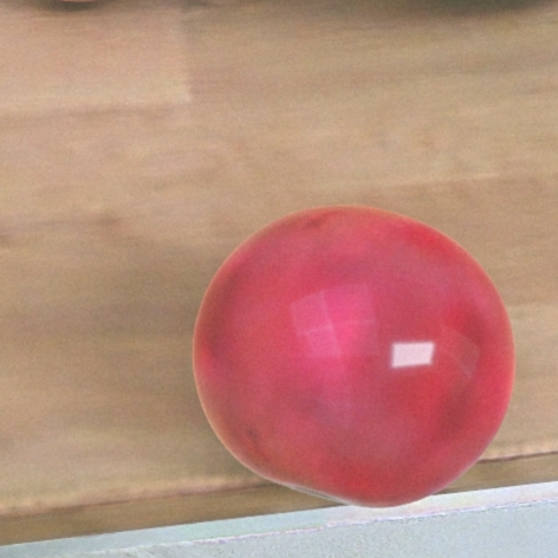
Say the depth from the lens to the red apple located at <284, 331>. 7.4 inches
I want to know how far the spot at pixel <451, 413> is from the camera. 7.5 inches
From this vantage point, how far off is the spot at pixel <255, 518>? 13.4 inches
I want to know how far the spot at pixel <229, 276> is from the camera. 8.1 inches
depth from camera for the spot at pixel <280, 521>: 13.4 inches
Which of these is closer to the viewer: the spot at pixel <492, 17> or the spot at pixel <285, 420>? the spot at pixel <285, 420>
